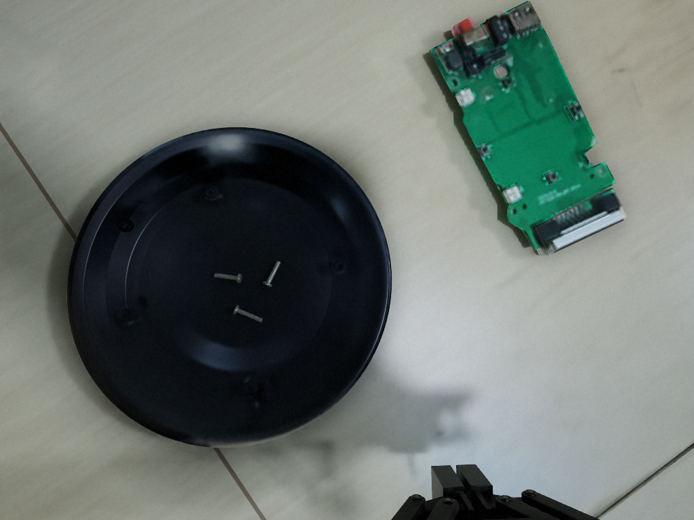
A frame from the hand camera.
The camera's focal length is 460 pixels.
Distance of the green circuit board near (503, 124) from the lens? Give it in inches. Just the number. 9.1
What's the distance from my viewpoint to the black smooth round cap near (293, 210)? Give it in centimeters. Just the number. 23.0
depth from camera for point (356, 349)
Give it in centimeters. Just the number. 21.9
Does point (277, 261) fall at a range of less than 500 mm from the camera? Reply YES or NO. YES
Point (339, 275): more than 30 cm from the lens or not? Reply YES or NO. NO
